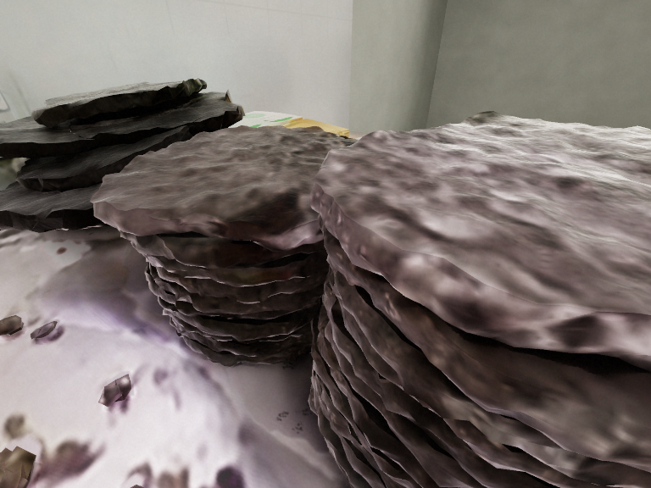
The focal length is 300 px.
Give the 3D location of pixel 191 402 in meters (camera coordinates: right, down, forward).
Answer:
(-0.094, 0.112, 0.208)

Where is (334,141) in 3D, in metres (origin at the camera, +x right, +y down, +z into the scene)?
(0.008, -0.091, 0.261)

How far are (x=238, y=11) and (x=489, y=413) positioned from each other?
125.2cm

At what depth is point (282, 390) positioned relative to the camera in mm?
215

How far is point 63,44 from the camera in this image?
2.135 ft

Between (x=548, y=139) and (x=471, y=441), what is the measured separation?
0.145m

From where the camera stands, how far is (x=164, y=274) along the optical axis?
0.593ft

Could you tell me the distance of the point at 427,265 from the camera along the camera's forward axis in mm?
69

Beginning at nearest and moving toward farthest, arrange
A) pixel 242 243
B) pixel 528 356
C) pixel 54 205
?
1. pixel 528 356
2. pixel 242 243
3. pixel 54 205

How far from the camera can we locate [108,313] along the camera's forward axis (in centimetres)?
28.0

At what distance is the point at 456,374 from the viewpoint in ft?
0.221

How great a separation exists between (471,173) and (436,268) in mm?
63

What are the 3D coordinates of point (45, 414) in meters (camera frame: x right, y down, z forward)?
(-0.191, 0.117, 0.202)

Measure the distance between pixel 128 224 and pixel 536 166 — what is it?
0.618 feet

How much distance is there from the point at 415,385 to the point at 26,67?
0.931 meters

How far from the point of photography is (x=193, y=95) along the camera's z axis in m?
0.424

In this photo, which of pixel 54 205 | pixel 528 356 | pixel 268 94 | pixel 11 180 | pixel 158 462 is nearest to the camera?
pixel 528 356

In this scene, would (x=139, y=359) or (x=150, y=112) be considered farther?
(x=150, y=112)

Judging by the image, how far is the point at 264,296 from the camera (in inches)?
6.68

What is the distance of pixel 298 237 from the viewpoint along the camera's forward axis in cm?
14.4

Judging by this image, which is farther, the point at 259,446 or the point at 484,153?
the point at 259,446

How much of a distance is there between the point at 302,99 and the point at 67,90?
89.3 centimetres

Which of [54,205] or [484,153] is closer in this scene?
[484,153]
